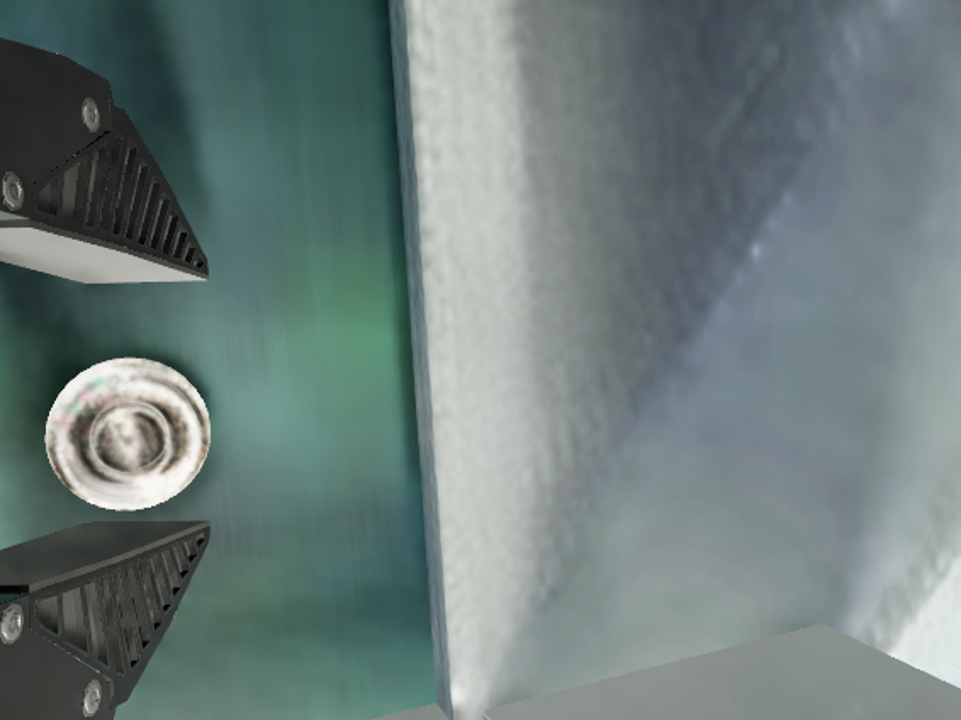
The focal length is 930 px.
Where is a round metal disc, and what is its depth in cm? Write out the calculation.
Pixel: (158, 420)
Endpoints: (128, 358), (128, 509)
Span in pixels = 509 - 358 = 151 px
Physical span: about 3.5 cm
Depth = focal length * physical span / span in pixels = 930 * 3.5 / 151 = 21.6 cm
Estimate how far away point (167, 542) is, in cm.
17.8
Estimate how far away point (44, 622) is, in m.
0.139
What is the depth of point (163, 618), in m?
0.176
